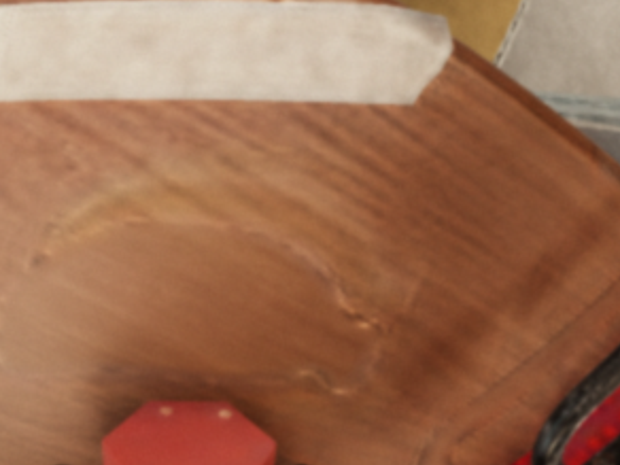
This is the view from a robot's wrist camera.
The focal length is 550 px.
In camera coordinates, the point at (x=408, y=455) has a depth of 16 centimeters.
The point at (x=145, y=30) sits 11 centimeters from the camera.
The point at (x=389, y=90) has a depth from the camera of 13 centimeters.
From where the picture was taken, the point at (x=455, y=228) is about 14 centimeters away.
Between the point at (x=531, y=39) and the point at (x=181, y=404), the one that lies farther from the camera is the point at (x=531, y=39).
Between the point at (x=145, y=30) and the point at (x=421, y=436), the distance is 14 centimeters.
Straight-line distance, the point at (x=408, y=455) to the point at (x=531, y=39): 86 centimeters.
